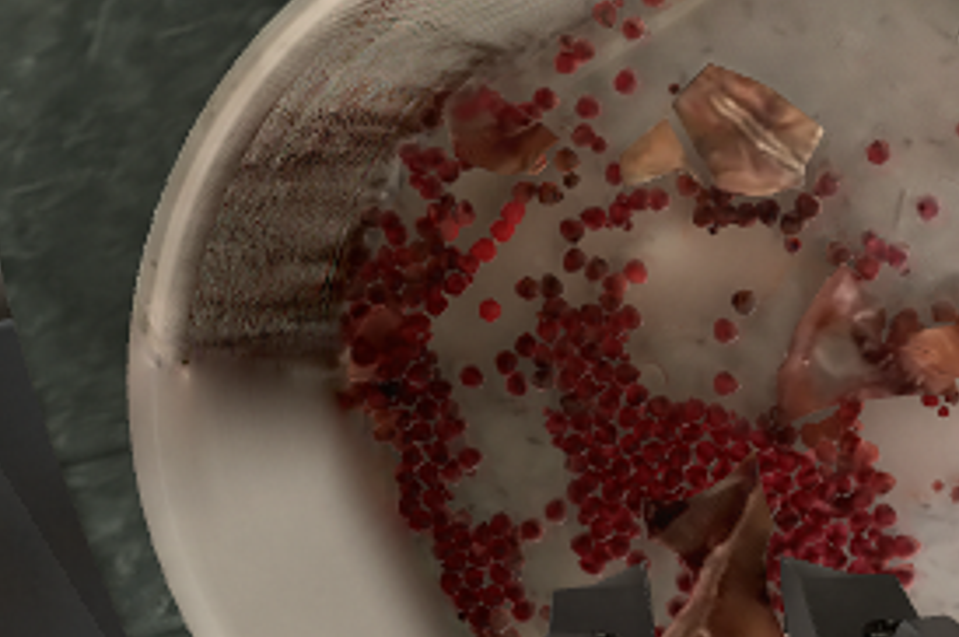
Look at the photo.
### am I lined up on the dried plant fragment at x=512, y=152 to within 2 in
no

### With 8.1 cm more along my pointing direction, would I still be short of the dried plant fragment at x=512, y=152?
no

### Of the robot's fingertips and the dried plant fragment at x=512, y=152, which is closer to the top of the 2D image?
the dried plant fragment at x=512, y=152

